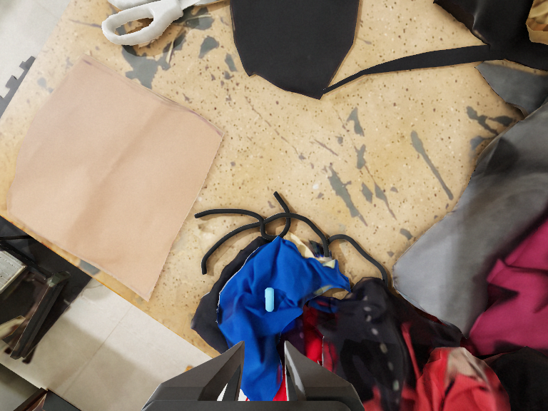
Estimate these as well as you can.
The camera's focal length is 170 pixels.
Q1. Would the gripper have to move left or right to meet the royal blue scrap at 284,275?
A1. Right.

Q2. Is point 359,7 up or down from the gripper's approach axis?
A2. Up.

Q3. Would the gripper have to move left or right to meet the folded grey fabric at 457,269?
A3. Right.

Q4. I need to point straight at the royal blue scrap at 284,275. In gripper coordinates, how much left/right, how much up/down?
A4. Right by 2.0cm, up by 3.0cm.

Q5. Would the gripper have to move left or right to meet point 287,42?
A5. Right.

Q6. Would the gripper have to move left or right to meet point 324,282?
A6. Right.

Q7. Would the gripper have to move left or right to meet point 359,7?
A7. Right.

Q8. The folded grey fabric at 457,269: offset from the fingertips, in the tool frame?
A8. Right by 21.1cm, up by 4.4cm, forward by 5.8cm.

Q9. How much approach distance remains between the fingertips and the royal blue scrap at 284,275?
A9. 8.1cm.

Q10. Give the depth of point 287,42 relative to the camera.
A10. 21.4cm.

